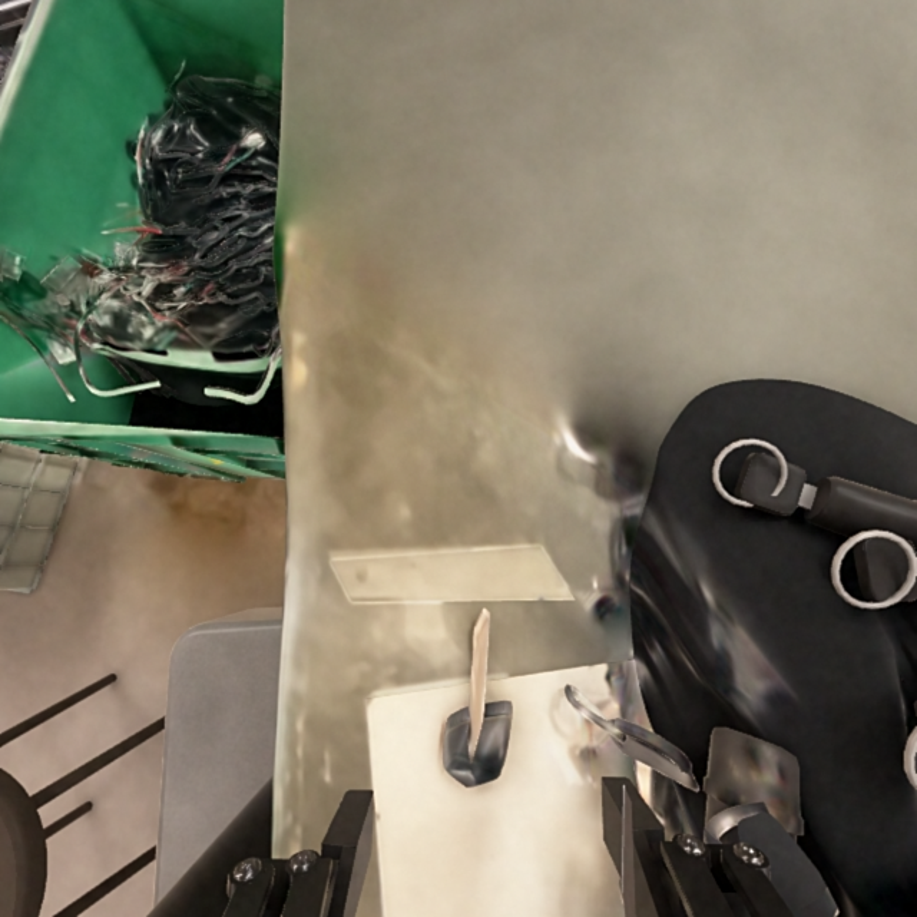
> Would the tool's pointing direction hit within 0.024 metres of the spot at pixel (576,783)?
no
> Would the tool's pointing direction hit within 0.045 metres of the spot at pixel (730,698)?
no
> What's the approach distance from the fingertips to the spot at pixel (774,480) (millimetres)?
Close to 29 millimetres.
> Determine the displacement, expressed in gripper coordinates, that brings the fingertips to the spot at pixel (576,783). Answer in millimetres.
In the end effector's own frame, reaching the spot at pixel (576,783) takes a move of 36 millimetres to the right, 20 millimetres down and 52 millimetres forward.
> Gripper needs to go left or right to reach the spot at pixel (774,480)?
From what I can see, right.
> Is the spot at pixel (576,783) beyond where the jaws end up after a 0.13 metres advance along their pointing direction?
no
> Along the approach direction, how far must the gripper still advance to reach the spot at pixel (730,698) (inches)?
The spot at pixel (730,698) is 0.9 inches ahead.
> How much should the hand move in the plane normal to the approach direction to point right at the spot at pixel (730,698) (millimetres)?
The gripper should go 78 millimetres to the right and 21 millimetres up.
